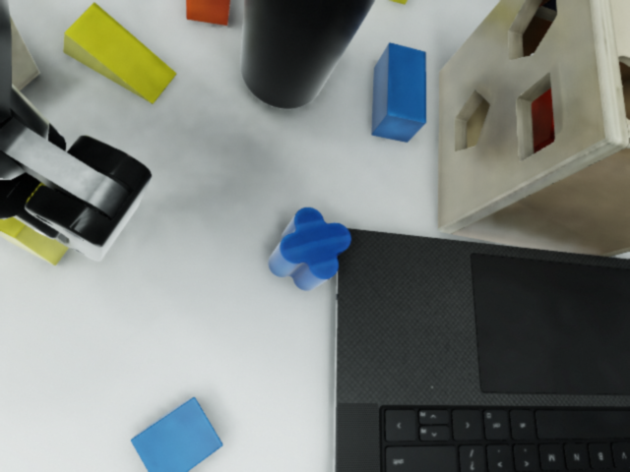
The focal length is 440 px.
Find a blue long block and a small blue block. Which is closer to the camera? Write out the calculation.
Blue long block: at (400, 102), depth ≈ 30.6 cm
Small blue block: at (164, 440), depth ≈ 22.4 cm
Depths: 22.4 < 30.6
Answer: small blue block
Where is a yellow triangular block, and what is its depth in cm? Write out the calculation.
Position in the image: (114, 49)
Opposite edges: (102, 75), (135, 37)
Apparent size = sqrt((135 - 102)^2 + (75 - 37)^2) = 50 px
Real size ≈ 3.2 cm
Depth = focal length * real size / apparent size = 440 * 3.2 / 50 = 28.2 cm
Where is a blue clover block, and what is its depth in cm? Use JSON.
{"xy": [311, 251], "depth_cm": 24.8}
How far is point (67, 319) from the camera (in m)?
0.24
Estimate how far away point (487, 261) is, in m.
0.31
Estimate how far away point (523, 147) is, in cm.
24.9
